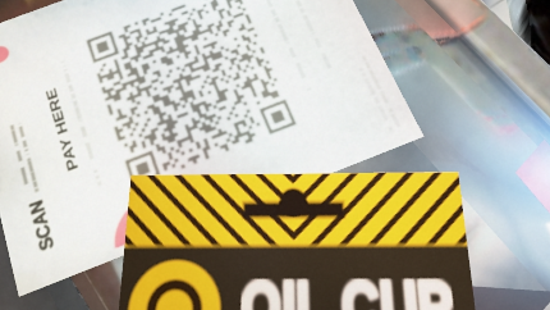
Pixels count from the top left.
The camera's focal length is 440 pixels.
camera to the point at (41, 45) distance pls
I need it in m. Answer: 0.254 meters.
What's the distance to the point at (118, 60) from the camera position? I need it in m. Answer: That's 0.249 meters.
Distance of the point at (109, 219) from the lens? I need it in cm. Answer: It's 22.5 centimeters away.
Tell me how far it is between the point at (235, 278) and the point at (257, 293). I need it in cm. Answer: My estimate is 0.7 centimeters.
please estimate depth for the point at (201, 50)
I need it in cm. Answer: It's about 24.9 centimeters away.
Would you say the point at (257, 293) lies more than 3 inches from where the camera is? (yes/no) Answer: yes
